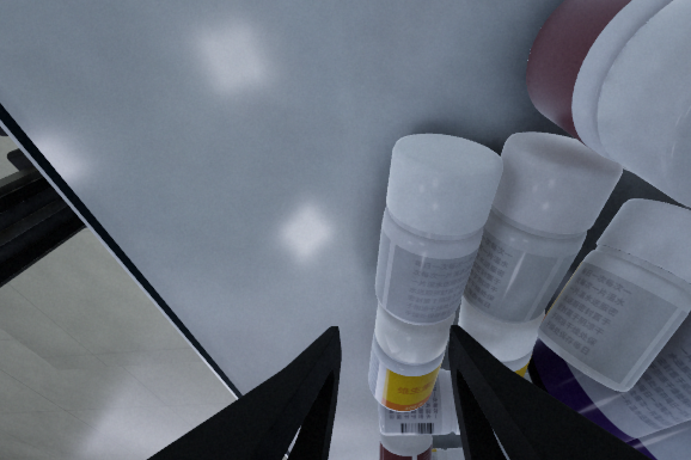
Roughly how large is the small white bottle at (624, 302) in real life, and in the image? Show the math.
Actual size ≈ 3.6 cm
Endpoints: (579, 370), (651, 263)
Apparent size = √((651 - 579)² + (370 - 263)²) = 129 px
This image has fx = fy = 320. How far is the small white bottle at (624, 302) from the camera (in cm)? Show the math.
Depth = focal length × actual size / apparent size = 320 × 3.6 / 129 = 8.9 cm
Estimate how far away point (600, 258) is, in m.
0.10
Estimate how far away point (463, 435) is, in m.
0.10
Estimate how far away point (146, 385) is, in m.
1.53
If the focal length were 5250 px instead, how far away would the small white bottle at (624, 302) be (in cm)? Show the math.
Depth = focal length × actual size / apparent size = 5250 × 3.6 / 129 = 146.5 cm
